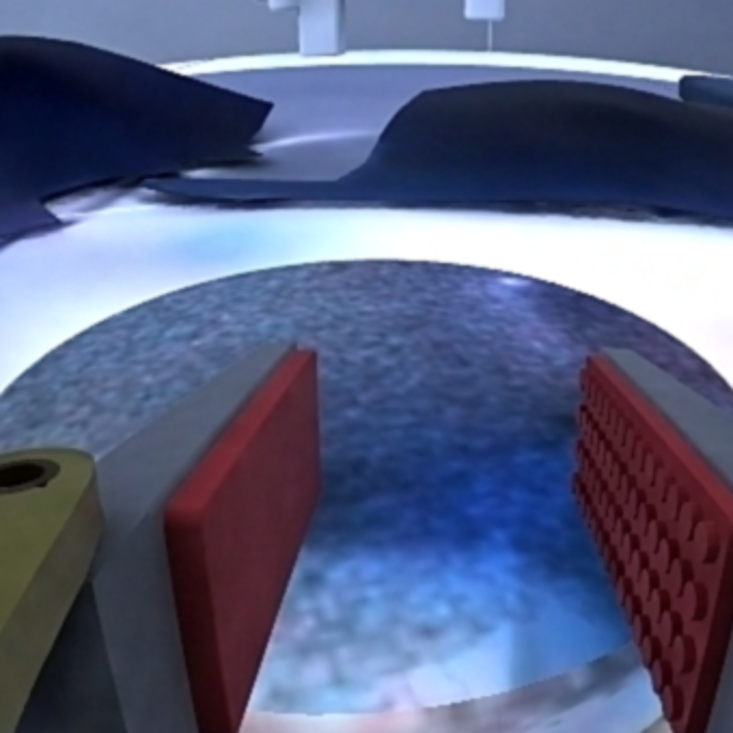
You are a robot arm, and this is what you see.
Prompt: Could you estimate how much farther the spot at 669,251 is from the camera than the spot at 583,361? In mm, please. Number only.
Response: 141

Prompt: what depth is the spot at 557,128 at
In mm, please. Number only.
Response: 403

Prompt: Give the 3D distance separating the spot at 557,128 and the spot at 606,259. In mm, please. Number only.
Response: 159

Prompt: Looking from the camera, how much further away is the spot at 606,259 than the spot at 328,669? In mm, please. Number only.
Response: 196

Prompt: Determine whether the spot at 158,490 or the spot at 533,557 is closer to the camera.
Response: spot at 158,490

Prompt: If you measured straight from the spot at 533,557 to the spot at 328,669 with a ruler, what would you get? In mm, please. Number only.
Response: 32

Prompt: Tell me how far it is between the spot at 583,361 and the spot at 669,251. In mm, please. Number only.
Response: 169

